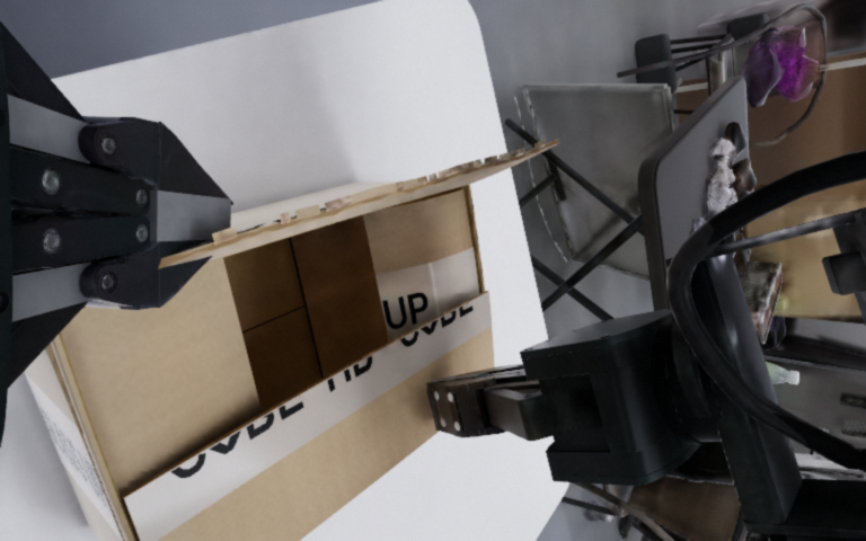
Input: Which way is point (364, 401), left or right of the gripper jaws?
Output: From what I can see, right.
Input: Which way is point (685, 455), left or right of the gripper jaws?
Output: From what I can see, right.
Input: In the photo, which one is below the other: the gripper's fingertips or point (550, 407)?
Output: In the photo, point (550, 407) is below the gripper's fingertips.
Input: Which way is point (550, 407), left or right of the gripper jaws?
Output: From what I can see, right.
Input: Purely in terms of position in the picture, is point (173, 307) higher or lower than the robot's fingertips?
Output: Point (173, 307) is lower in the picture.
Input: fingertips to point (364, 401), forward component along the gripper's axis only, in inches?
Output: Point (364, 401) is 4.0in ahead.
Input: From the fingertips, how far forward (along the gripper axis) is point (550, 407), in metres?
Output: Roughly 0.051m.
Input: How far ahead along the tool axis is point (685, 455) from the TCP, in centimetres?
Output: About 4.3cm, forward only.
